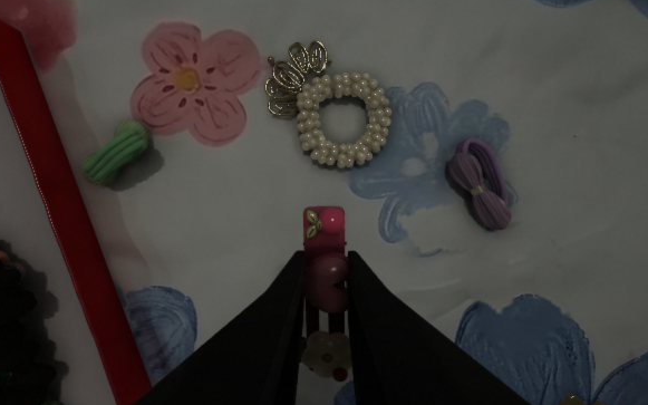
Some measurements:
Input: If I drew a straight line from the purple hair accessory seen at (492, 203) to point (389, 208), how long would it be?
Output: ~6.1cm
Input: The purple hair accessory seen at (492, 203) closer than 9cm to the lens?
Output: no
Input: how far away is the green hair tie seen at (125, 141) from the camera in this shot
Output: ~16.7cm
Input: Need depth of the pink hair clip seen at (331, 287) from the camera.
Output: ~10.8cm
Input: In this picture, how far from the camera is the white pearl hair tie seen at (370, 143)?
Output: ~18.9cm
